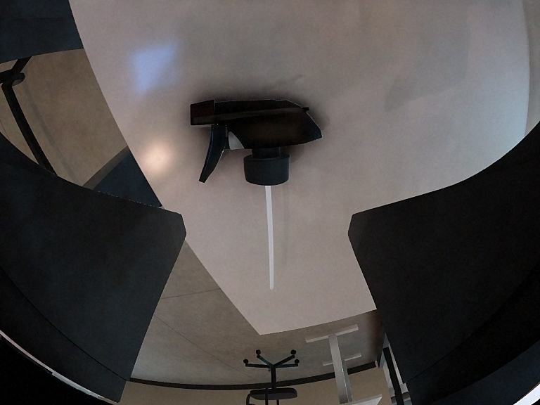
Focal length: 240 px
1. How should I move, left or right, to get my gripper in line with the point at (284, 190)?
Right, as far as I can tell.
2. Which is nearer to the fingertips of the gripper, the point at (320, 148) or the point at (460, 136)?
The point at (320, 148) is nearer.
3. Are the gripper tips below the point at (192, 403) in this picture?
No.
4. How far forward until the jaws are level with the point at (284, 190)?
89 millimeters more.
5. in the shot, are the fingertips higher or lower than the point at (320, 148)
The fingertips are lower in the shot.
